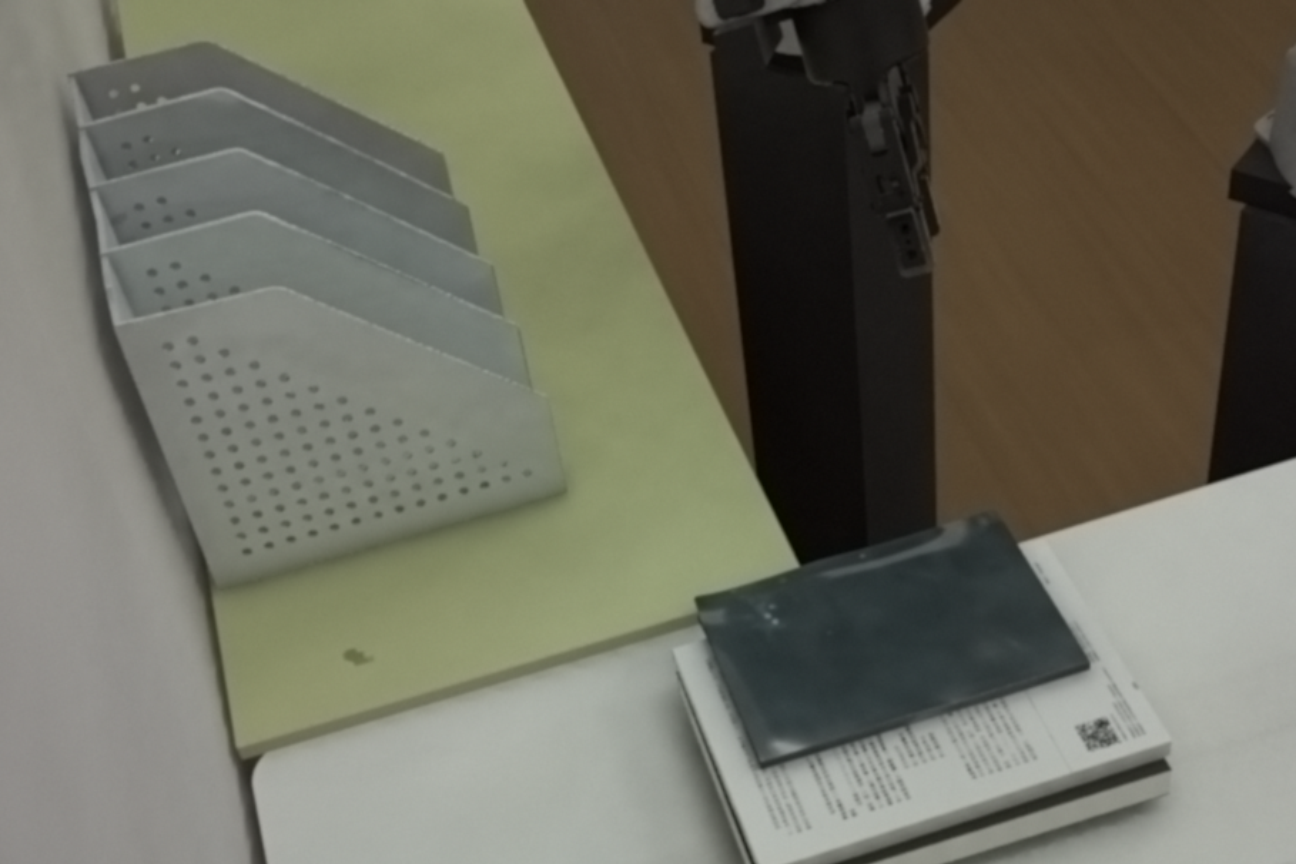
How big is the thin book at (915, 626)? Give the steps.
Actual span ≈ 21.1 cm
Opposite edges: (727, 683), (1044, 588)
Span in the image = √((1044 − 727)² + (683 − 588)²) = 331 px
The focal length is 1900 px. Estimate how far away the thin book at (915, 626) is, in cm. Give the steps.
Distance = focal length × actual span / span in the image = 1900 × 21.1 / 331 = 121.1 cm
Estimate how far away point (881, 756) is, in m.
1.130
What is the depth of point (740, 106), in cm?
169.7
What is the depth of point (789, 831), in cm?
109.7
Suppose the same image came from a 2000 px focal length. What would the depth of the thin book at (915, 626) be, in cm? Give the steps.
Distance = focal length × actual span / span in the image = 2000 × 21.1 / 331 = 127.5 cm
